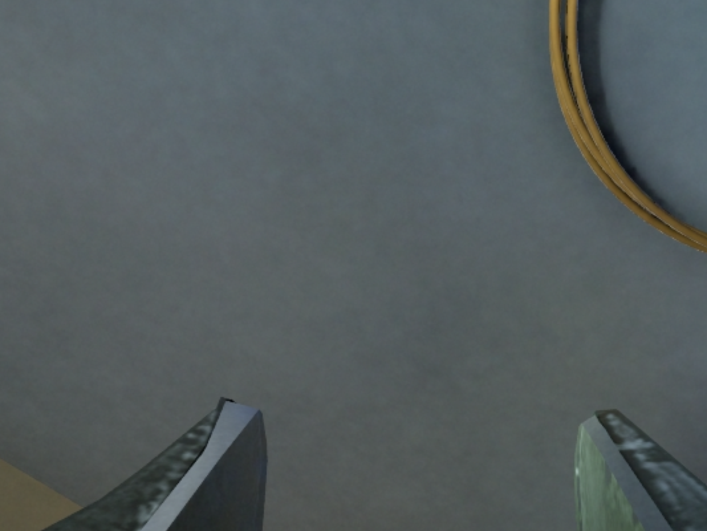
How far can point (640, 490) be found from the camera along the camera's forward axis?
0.360 ft

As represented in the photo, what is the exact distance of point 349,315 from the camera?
0.280 metres

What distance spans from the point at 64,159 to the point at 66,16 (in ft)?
0.115

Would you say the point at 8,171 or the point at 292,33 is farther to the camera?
the point at 8,171

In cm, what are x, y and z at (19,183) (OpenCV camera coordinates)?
(-7.4, -1.8, 26.9)

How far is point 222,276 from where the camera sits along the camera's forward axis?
0.278 meters

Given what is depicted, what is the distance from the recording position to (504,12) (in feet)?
0.762

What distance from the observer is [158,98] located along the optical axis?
251 mm

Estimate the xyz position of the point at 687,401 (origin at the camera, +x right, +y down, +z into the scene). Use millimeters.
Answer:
(80, 32, 285)

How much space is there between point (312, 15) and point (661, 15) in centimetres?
6.7

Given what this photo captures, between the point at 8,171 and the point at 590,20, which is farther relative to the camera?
the point at 8,171

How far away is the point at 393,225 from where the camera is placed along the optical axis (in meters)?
0.263

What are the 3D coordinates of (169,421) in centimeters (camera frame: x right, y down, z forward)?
(-4.8, 4.0, 31.3)

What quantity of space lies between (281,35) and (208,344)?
0.087 m

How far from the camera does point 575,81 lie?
0.232 metres

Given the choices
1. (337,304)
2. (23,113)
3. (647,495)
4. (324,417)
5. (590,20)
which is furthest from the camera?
(324,417)

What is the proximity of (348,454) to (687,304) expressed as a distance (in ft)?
0.310

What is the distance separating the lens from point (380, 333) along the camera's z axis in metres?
0.282

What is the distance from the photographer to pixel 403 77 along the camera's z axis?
0.794 ft

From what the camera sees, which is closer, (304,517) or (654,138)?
(654,138)

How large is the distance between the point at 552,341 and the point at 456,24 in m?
0.082

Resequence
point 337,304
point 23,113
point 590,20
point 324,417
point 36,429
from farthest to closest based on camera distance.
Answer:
1. point 36,429
2. point 324,417
3. point 337,304
4. point 23,113
5. point 590,20
